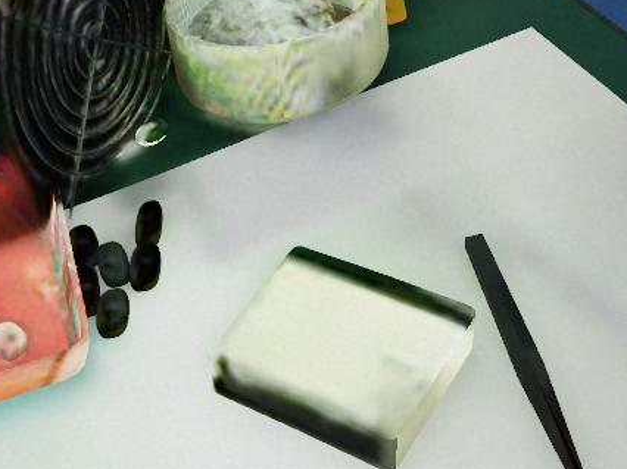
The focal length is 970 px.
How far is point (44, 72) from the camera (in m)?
0.352
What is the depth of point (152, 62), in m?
0.416
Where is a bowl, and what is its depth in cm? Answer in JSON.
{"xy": [312, 41], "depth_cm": 36.6}
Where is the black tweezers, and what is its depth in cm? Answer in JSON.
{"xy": [480, 252], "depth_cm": 31.6}
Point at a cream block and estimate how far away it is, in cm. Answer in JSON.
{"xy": [281, 359], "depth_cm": 28.9}
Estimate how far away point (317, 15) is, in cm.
39.0
